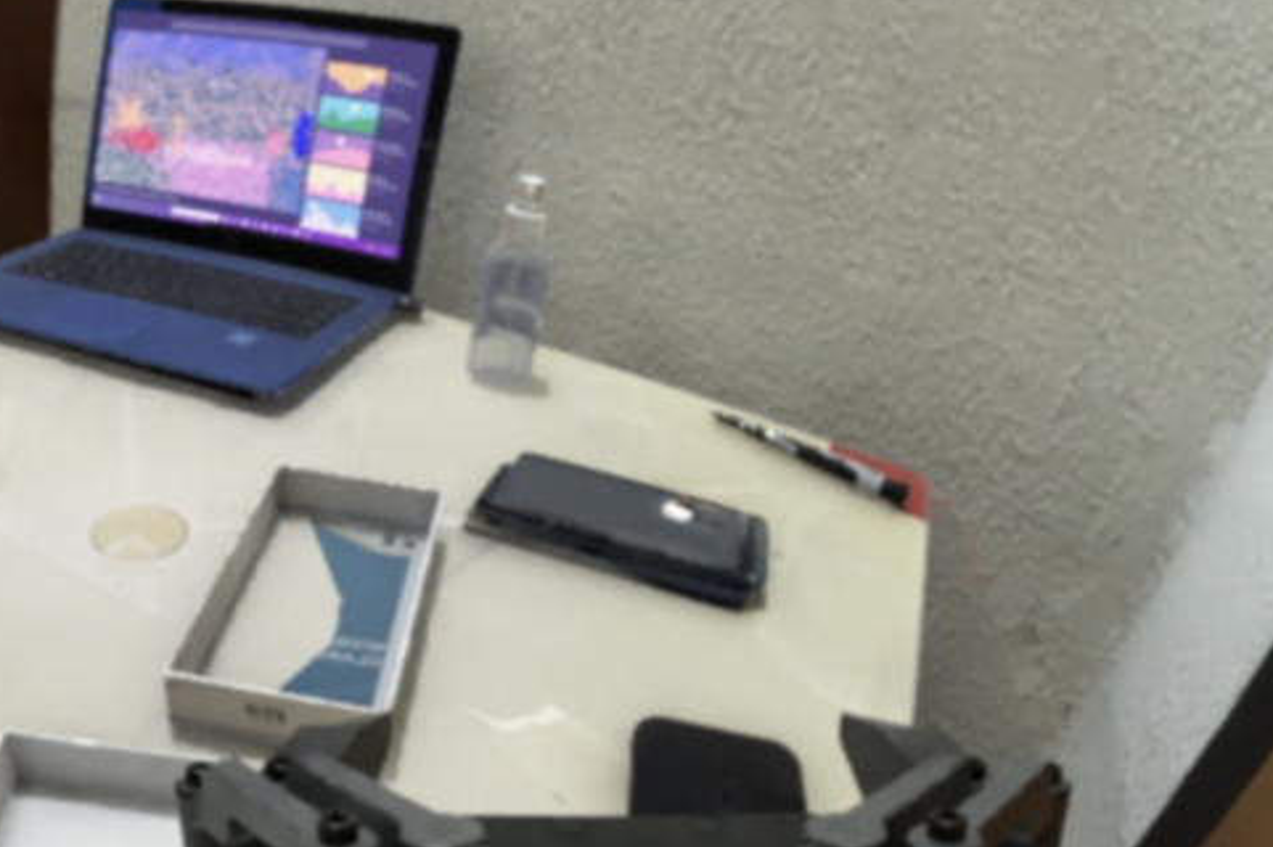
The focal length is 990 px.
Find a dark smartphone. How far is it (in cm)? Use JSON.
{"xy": [694, 528], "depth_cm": 54.4}
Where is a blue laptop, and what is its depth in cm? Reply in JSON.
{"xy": [194, 279], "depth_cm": 72.4}
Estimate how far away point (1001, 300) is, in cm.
68.9
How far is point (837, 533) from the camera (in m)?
0.604
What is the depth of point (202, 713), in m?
0.362
